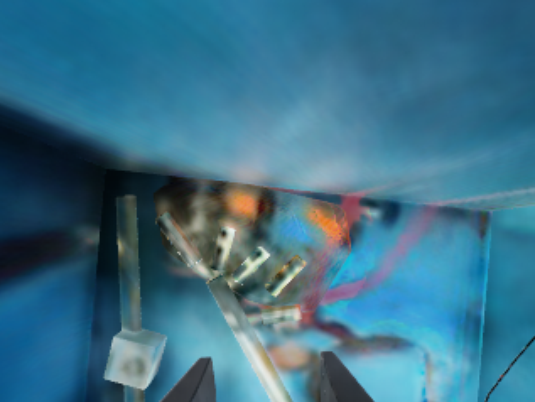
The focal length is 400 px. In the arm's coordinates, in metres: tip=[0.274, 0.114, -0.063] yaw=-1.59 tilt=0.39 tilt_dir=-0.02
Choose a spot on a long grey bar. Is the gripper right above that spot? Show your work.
Long grey bar: pixel (267, 370)
Where the gripper would land: (268, 361)
Error right in the image ≈ 0.000 m
Error up in the image ≈ -0.002 m
Image right, in the arm's axes = (cos(yaw), sin(yaw)) = (cos(-1.59), sin(-1.59)) = (-0.019, -1.000)
Image up, in the arm's axes = (-sin(yaw), cos(yaw)) = (1.000, -0.019)
Move = error right × image right + error up × image up = 0.000 × (-0.019, -1.000) + (-0.002) × (1.000, -0.019) = (-0.002, 0.000) m
Goal = tip + move = (0.274, 0.114) + (-0.002, 0.000) = (0.272, 0.114) m
Distance to move = √((-0.002)² + 0.000²) = 0.002 m
Lined up (within 0.02 m)? 0.002 < 0.02, so yes
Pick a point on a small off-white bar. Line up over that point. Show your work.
Small off-white bar: pixel (253, 259)
Where the gripper would land: (268, 361)
Error right in the image ≈ -0.003 m
Error up in the image ≈ 0.028 m
Image right, in the arm's axes = (cos(yaw), sin(yaw)) = (cos(-1.59), sin(-1.59)) = (-0.019, -1.000)
Image up, in the arm's axes = (-sin(yaw), cos(yaw)) = (1.000, -0.019)
Move = error right × image right + error up × image up = -0.003 × (-0.019, -1.000) + 0.028 × (1.000, -0.019) = (0.028, 0.002) m
Goal = tip + move = (0.274, 0.114) + (0.028, 0.002) = (0.302, 0.116) m
Distance to move = √(0.028² + 0.002²) = 0.028 m
Lined up before moving (within 0.02 m)? 0.028 ≥ 0.02, so no
